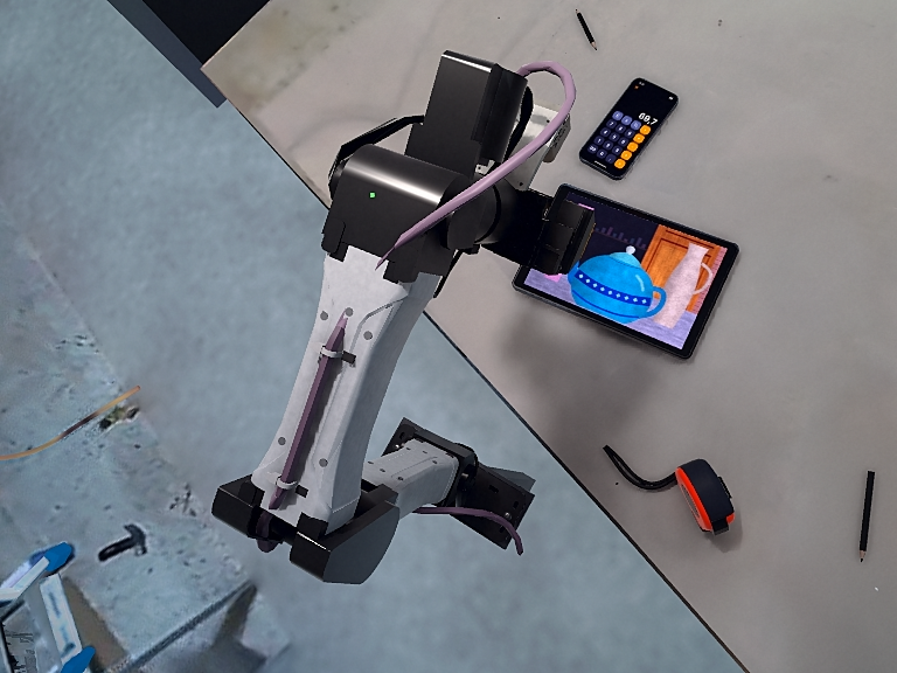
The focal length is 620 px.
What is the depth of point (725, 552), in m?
0.755
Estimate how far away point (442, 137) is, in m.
0.410
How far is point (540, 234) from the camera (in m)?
0.516
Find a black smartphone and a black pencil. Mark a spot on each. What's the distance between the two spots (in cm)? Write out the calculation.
Black smartphone: pixel (625, 138), depth ≈ 89.3 cm
Black pencil: pixel (866, 527), depth ≈ 72.2 cm
Difference in the image plane ≈ 55.6 cm
Depth difference = 89.3 - 72.2 = 17.1 cm
Total distance = √(difference in the image plane² + depth difference²) = √(55.6² + 17.1²) = 58.2 cm
